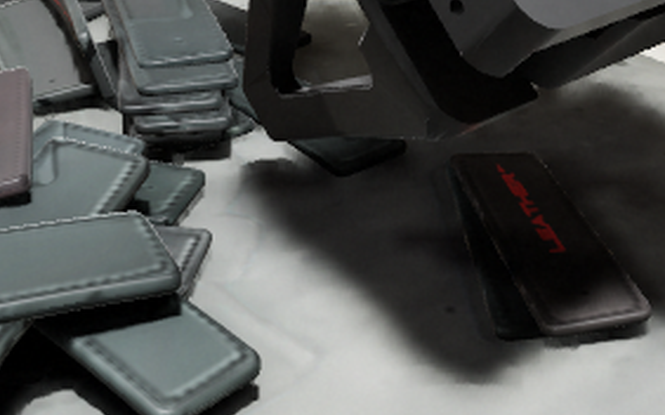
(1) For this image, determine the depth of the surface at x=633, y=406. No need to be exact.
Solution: The surface at x=633, y=406 sits about 18 cm away.
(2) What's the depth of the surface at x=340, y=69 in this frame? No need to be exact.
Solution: The surface at x=340, y=69 sits about 30 cm away.
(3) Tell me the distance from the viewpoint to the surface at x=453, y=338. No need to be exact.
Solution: I'd estimate 20 cm.
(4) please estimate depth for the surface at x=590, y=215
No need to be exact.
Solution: 23 cm or so.
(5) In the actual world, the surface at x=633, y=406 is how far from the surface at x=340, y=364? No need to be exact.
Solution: I'd say 5 cm.
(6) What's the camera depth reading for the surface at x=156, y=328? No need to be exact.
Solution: Depth: 18 cm.
